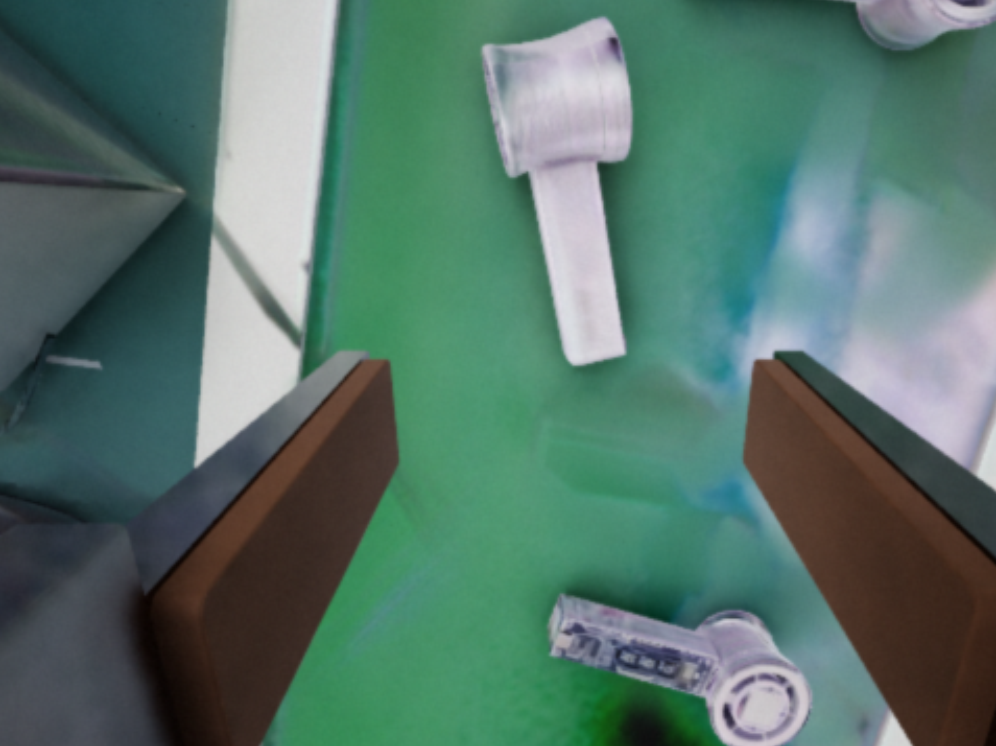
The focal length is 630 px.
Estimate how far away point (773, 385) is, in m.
0.074
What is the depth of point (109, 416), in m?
0.297
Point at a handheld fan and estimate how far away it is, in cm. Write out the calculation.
Position in the image: (575, 84)
Endpoints: (547, 38), (618, 356)
Span in the image = √((618 - 547)² + (356 - 38)²) = 326 px
Physical span ≈ 14.4 cm
Distance = focal length · physical span / span in the image = 630 · 14.4 / 326 = 27.8 cm
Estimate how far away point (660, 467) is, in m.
0.367
